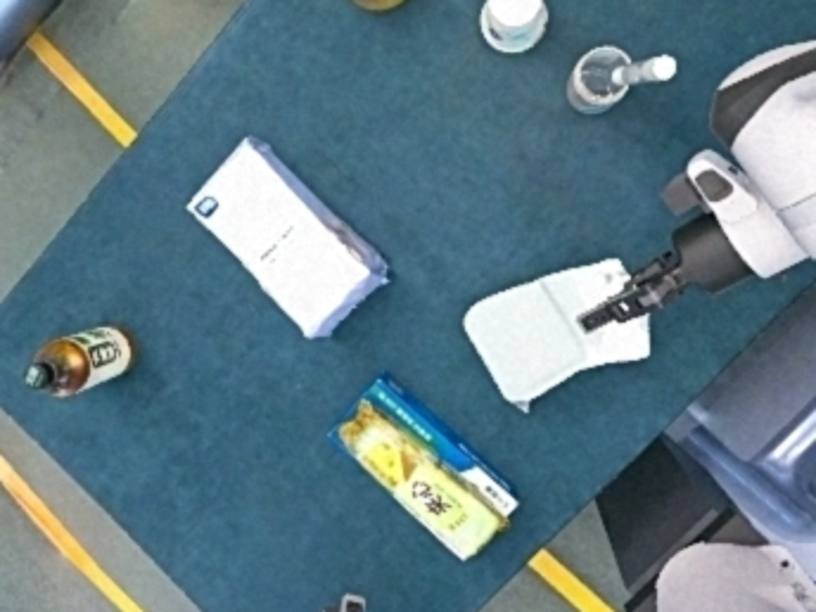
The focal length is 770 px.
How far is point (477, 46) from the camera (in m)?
0.913
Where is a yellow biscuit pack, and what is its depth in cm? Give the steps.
Position in the image: (413, 489)
Opposite edges: (353, 418), (490, 540)
Span in pixels = √((490 − 353)² + (540 − 418)²) = 183 px
Actual span ≈ 19.7 cm
Distance = focal length × actual span / span in pixels = 770 × 19.7 / 183 = 82.9 cm
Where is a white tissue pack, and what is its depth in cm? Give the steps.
Position in the image: (330, 264)
Opposite edges: (218, 170), (355, 308)
Span in pixels = √((355 − 218)² + (308 − 170)²) = 194 px
Actual span ≈ 22.2 cm
Distance = focal length × actual span / span in pixels = 770 × 22.2 / 194 = 88.1 cm
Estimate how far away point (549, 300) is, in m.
0.845
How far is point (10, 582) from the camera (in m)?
1.929
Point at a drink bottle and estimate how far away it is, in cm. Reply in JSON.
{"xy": [69, 354], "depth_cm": 87.1}
